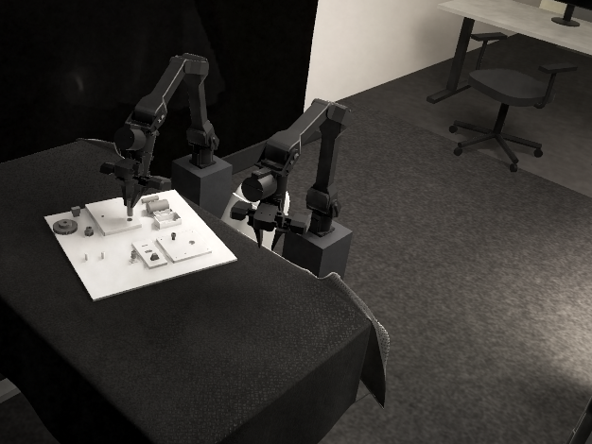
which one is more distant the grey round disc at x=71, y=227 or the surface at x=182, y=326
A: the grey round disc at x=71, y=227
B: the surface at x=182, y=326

A

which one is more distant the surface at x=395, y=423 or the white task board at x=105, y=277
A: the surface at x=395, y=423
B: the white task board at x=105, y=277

A

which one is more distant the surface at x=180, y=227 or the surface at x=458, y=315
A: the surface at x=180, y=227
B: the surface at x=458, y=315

B

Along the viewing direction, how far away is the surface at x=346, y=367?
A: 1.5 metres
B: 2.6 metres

A

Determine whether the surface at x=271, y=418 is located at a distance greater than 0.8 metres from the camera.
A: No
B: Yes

B

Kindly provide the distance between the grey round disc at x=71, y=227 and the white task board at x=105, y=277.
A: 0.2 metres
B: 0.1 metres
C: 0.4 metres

A

